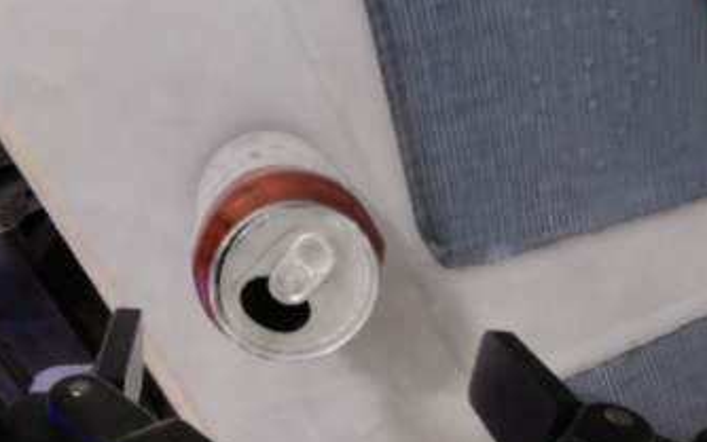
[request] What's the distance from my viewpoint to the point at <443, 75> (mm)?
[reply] 314mm.
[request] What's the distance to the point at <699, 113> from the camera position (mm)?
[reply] 345mm.
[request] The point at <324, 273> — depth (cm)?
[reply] 20.2cm.
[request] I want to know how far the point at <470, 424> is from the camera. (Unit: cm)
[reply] 37.6cm.
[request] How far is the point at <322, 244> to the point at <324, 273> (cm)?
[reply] 0.9cm.
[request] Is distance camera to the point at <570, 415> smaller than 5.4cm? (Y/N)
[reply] N.
